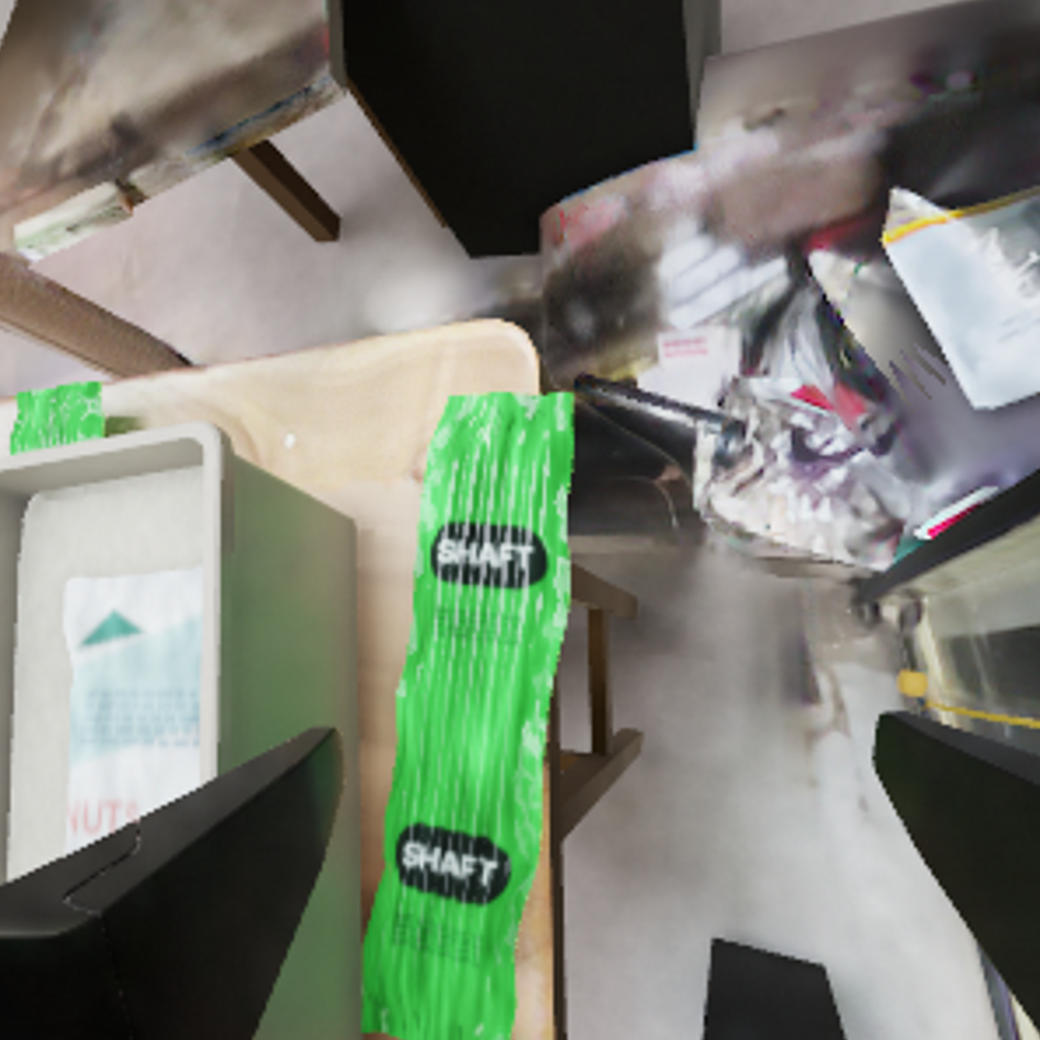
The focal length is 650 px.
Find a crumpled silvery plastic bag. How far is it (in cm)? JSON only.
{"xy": [814, 460], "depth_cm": 75.0}
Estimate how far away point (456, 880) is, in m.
0.240
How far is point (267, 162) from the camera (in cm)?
100.6
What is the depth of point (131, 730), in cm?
20.5
